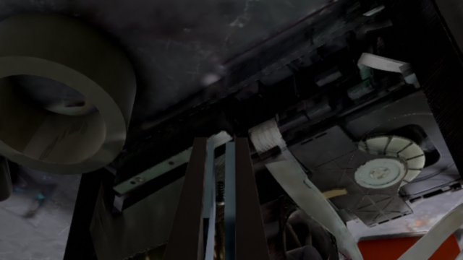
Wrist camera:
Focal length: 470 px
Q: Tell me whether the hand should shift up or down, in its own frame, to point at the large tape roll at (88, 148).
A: down
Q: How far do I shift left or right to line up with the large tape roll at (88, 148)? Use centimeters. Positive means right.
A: -11.1
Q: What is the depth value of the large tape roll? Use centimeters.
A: 37.6
